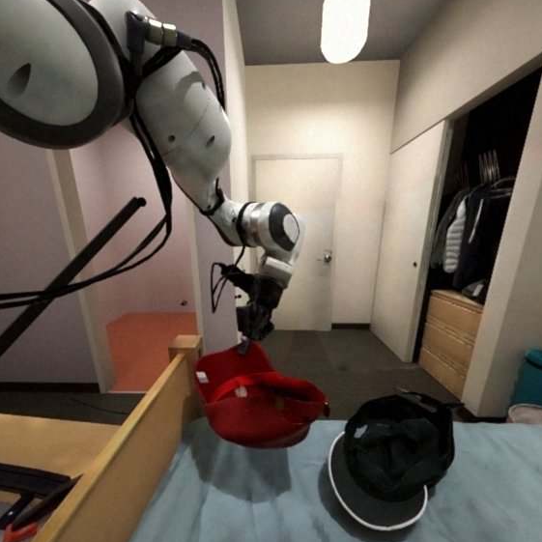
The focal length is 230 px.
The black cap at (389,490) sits 359 millimetres from the camera.
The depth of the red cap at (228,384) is 454 millimetres.
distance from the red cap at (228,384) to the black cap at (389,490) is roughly 336 millimetres
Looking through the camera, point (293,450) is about 429 millimetres away.
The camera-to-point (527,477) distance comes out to 392 millimetres.
